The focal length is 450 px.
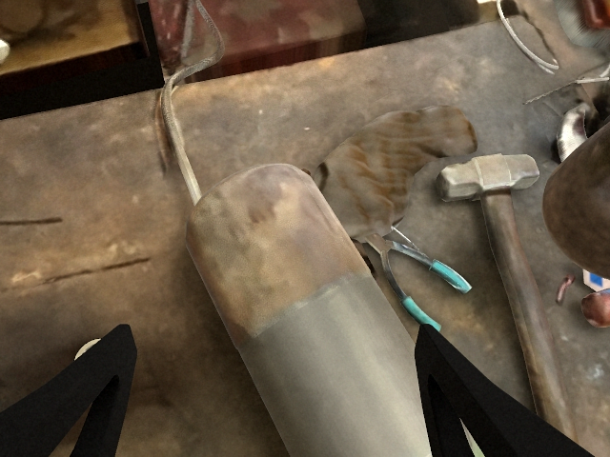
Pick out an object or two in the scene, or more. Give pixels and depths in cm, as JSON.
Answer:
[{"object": "teal handled pliers", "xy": [414, 309], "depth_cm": 46.0}, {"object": "sledgehammer", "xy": [486, 175], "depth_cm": 48.6}]

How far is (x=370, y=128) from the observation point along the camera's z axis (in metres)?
0.522

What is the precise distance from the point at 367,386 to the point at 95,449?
8.90 inches

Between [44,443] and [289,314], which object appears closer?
[44,443]

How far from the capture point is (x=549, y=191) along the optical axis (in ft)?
1.093

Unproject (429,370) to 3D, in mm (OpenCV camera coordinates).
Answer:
(35, 41, 130)

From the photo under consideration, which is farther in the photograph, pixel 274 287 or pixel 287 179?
pixel 287 179

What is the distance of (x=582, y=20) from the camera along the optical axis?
608 millimetres

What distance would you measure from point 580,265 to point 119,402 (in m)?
0.316

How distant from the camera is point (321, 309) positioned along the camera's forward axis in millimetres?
334

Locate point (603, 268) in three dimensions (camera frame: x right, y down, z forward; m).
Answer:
(0.201, 0.027, 0.311)

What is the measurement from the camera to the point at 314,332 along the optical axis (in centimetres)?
32.8

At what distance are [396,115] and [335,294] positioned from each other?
276 mm

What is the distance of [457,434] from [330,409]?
204mm

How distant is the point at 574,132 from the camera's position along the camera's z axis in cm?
54.1

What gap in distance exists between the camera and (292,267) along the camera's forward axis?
0.343 m

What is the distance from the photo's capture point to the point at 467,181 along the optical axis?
1.592 ft

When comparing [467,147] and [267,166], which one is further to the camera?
[467,147]
